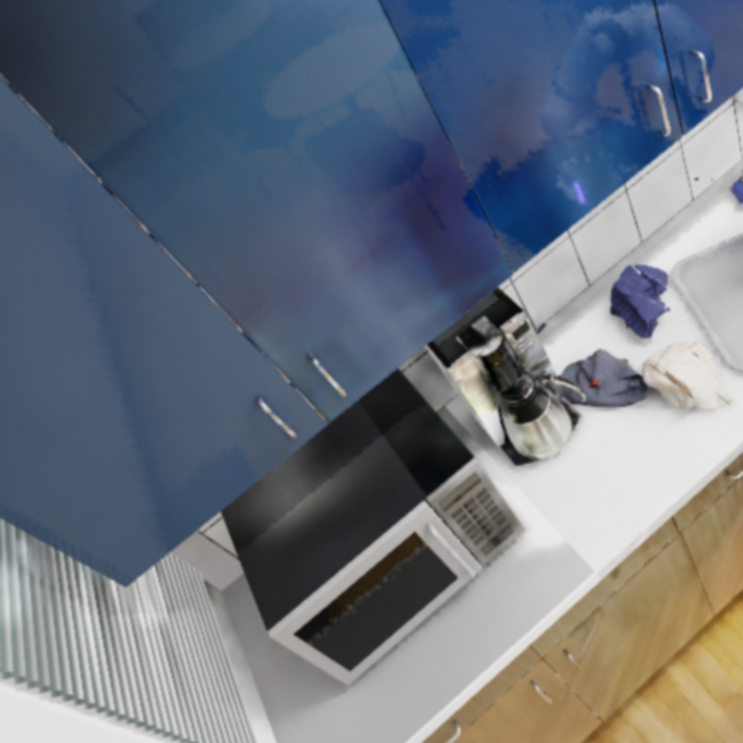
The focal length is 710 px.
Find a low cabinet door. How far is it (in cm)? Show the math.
Position in the image: (607, 643)
Edges: (572, 690), (696, 573)
Span in pixels = sqrt((696 - 572)^2 + (690 - 573)^2) = 170 px
Actual span ≈ 42.5 cm
Depth = focal length * actual span / span in pixels = 710 * 42.5 / 170 = 177.5 cm
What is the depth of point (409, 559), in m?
1.409
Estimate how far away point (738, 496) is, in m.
1.727
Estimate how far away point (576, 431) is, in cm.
172.0
